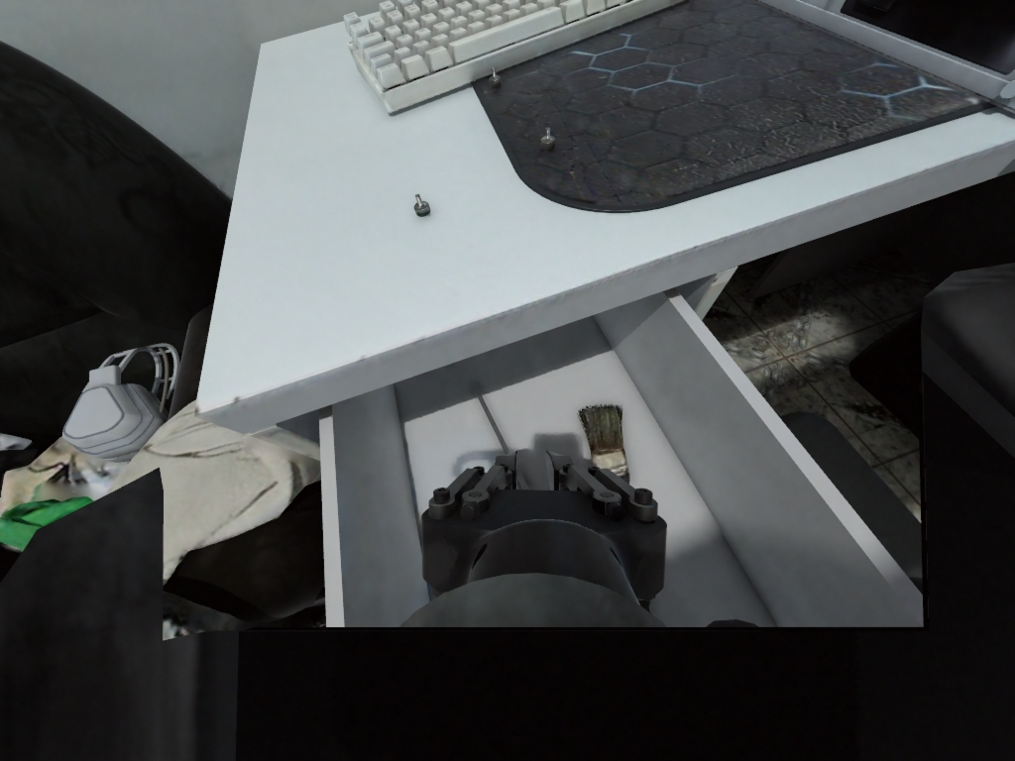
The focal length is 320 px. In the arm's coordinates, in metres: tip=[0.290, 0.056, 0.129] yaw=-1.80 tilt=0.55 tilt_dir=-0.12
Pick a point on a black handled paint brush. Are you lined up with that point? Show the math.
Black handled paint brush: at (601, 425)
Where the gripper would land: (535, 477)
Offset right in the picture ≈ 0.070 m
Offset up in the picture ≈ 0.050 m
Picture right, in the arm's axes = (cos(yaw), sin(yaw)) = (cos(-1.80), sin(-1.80)) = (-0.227, -0.974)
Picture up, in the arm's axes = (-sin(yaw), cos(yaw)) = (0.974, -0.227)
Move = offset right * picture right + offset up * picture up = 0.070 * (-0.227, -0.974) + 0.050 * (0.974, -0.227) = (0.033, -0.080) m
Target = tip + move = (0.290, 0.056) + (0.033, -0.080) = (0.323, -0.024) m
Distance to move = sqrt(0.033^2 + (-0.080)^2) = 0.087 m
Lined up (within 0.02 m)? 0.087 >= 0.02, so no
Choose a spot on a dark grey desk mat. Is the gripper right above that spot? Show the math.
Dark grey desk mat: at (741, 126)
Where the gripper would land: (535, 477)
Offset right in the picture ≈ 0.164 m
Offset up in the picture ≈ 0.216 m
Picture right, in the arm's axes = (cos(yaw), sin(yaw)) = (cos(-1.80), sin(-1.80)) = (-0.227, -0.974)
Picture up, in the arm's axes = (-sin(yaw), cos(yaw)) = (0.974, -0.227)
Move = offset right * picture right + offset up * picture up = 0.164 * (-0.227, -0.974) + 0.216 * (0.974, -0.227) = (0.173, -0.209) m
Target = tip + move = (0.290, 0.056) + (0.173, -0.209) = (0.463, -0.153) m
Distance to move = sqrt(0.173^2 + (-0.209)^2) = 0.271 m
Lined up (within 0.02 m)? 0.271 >= 0.02, so no
